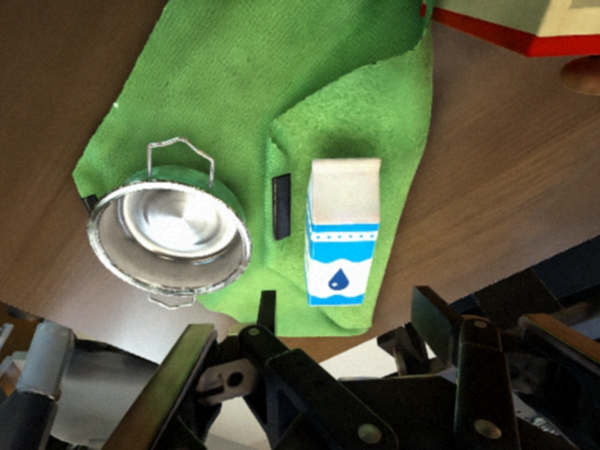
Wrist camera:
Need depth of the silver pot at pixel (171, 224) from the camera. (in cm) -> 22 cm
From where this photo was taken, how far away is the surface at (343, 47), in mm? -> 161 mm
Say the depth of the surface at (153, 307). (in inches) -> 12 in
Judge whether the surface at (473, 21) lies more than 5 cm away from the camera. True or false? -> true
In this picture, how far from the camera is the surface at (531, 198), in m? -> 0.23 m
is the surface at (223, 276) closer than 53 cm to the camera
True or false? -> true
